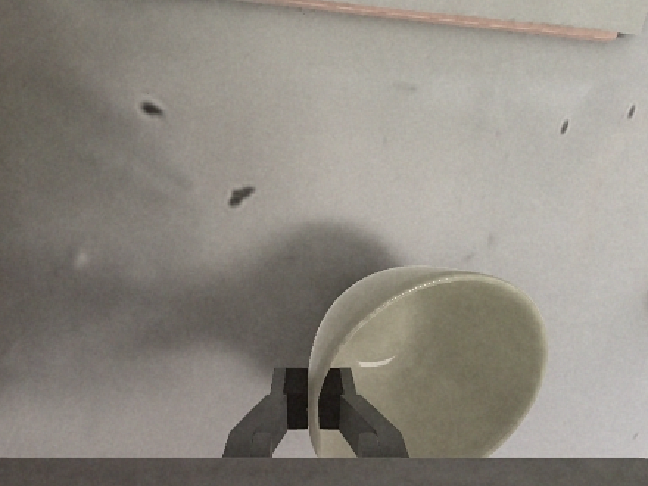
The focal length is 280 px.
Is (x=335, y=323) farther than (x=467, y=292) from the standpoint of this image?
No

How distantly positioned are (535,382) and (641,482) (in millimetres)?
64

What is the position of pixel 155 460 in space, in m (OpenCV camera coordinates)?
(-0.046, 0.059, 0.068)

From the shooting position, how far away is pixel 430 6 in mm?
141

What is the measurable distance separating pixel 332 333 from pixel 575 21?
0.207 metres

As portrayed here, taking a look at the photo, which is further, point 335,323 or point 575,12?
point 575,12

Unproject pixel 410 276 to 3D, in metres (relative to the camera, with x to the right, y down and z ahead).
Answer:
(0.031, 0.015, 0.109)

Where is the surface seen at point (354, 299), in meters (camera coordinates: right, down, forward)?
(0.010, 0.025, 0.113)

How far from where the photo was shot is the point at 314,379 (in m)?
0.101

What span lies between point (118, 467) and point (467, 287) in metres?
0.146

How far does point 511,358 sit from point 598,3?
192 mm

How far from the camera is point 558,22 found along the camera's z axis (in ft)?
0.530

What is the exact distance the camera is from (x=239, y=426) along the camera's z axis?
87 mm

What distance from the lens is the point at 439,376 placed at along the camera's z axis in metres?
0.166

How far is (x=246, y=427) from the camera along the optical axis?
0.283ft

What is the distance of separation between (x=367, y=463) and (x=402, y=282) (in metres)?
0.057

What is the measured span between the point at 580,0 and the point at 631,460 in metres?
0.207

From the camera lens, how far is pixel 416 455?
14.1 centimetres

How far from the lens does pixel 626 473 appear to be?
0.074 meters

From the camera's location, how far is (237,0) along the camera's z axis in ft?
0.398

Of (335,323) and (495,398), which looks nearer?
(335,323)

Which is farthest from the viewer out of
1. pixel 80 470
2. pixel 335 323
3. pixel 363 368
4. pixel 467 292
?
pixel 363 368

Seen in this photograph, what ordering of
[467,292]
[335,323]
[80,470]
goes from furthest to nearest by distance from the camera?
[467,292] → [335,323] → [80,470]
